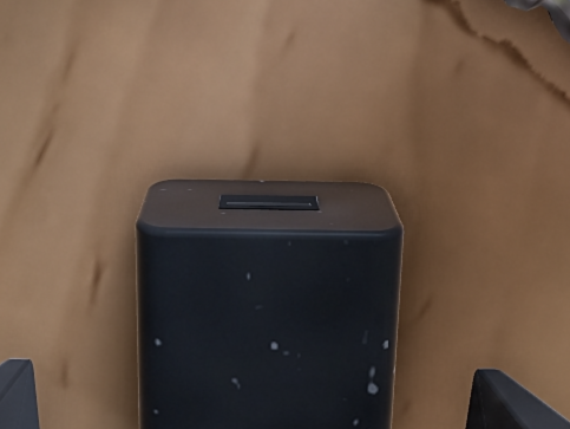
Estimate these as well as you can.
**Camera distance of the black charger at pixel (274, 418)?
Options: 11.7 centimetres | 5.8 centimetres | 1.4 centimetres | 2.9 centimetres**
11.7 centimetres

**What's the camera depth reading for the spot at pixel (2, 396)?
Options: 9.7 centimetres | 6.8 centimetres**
9.7 centimetres

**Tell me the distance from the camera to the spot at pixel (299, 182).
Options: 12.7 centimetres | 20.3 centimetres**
12.7 centimetres

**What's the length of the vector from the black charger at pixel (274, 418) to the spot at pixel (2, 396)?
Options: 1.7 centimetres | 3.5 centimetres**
3.5 centimetres

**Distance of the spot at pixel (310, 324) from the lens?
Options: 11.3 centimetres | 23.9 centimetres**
11.3 centimetres

